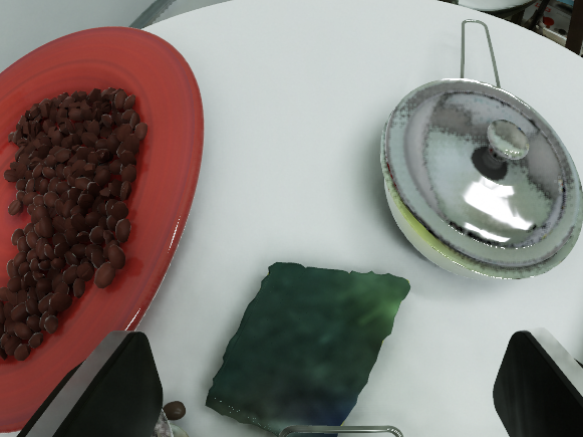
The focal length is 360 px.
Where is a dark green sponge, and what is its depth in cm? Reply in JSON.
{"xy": [321, 316], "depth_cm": 13.5}
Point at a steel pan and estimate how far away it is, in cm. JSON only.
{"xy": [456, 266], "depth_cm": 14.2}
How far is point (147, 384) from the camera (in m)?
0.066
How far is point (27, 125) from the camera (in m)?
0.167
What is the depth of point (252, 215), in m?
0.163
